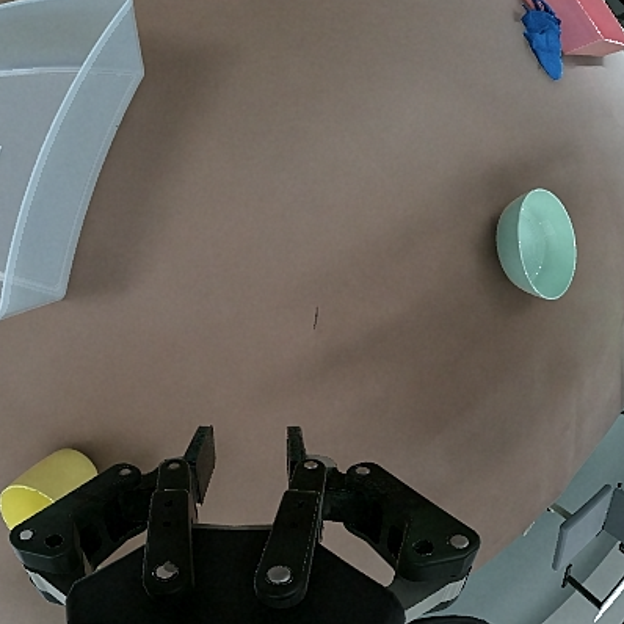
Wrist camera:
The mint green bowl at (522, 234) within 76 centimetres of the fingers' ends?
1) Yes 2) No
1) Yes
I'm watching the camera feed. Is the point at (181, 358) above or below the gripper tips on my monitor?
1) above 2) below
1) above
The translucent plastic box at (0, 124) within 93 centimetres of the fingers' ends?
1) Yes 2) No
1) Yes
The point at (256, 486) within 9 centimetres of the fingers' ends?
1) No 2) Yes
1) No
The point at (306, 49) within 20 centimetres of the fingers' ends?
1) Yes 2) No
2) No
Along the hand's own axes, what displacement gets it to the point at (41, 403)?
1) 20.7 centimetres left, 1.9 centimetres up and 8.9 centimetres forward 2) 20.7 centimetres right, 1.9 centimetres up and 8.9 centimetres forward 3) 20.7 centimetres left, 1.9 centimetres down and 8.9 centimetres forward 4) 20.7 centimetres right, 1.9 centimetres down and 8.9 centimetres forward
3) 20.7 centimetres left, 1.9 centimetres down and 8.9 centimetres forward
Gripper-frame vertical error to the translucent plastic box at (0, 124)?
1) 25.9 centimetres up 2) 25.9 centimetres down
1) 25.9 centimetres up
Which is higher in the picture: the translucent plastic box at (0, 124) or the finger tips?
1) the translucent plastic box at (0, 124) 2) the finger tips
1) the translucent plastic box at (0, 124)
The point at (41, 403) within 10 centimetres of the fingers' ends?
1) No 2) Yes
1) No
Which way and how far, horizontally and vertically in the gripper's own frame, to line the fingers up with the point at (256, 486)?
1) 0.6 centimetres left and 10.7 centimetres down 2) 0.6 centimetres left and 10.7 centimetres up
1) 0.6 centimetres left and 10.7 centimetres down
